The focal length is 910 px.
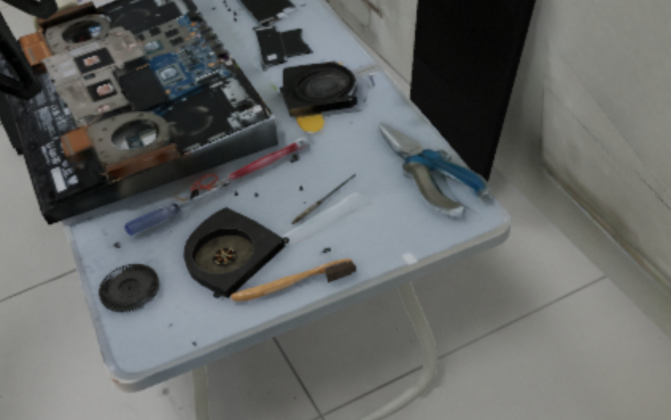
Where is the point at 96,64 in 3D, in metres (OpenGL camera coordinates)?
(-0.289, 0.176, -1.090)

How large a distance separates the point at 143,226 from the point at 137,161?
7.3cm

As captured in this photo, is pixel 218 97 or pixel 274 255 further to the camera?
pixel 218 97

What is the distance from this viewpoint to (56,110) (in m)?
1.063

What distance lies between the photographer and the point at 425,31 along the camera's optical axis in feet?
4.172

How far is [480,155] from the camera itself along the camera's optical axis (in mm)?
1208

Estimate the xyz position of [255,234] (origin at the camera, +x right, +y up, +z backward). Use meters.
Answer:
(-0.079, -0.024, -0.891)

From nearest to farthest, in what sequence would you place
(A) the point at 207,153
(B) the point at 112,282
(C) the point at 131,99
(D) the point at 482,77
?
(B) the point at 112,282, (A) the point at 207,153, (C) the point at 131,99, (D) the point at 482,77

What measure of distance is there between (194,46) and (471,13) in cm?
34.9

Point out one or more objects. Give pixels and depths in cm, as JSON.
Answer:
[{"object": "pliers", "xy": [422, 175], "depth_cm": 92.5}, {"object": "laptop internals", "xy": [85, 67], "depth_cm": 108.8}, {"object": "red screwdriver", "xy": [302, 142], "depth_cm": 98.7}, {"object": "black laptop fan", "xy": [209, 258], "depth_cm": 88.8}]

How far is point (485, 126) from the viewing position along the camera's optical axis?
3.879 feet

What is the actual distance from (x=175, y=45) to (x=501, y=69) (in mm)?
401

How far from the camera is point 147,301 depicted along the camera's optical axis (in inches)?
33.48

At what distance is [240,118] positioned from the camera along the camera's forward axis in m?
0.979

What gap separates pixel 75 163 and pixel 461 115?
20.61 inches

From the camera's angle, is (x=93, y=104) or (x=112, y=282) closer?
(x=112, y=282)

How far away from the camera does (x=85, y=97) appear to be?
104.1 cm

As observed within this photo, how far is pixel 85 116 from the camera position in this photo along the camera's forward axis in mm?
1015
